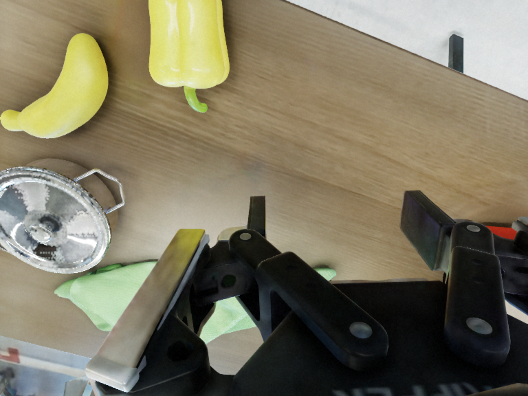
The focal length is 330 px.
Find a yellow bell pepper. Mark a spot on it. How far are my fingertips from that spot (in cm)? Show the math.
Where the fingertips would meet: pixel (330, 204), depth ≈ 17.2 cm
Yellow bell pepper: pixel (200, 43), depth ≈ 18.4 cm
Ahead = object depth - fingertip depth = 18.4 - 17.2 = 1.2 cm
Right of the fingertips ≈ -7.0 cm
Down from the fingertips ≈ -8.9 cm
Straight-line distance = sqrt(ahead^2 + right^2 + down^2) = sqrt(1.2^2 + (-7.0)^2 + (-8.9)^2) = 11.4 cm
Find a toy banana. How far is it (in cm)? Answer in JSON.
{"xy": [51, 120], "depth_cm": 22.4}
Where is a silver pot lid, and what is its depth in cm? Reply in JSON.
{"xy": [59, 224], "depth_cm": 26.7}
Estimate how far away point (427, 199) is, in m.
0.148
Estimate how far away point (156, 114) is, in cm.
24.9
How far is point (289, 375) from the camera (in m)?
0.071
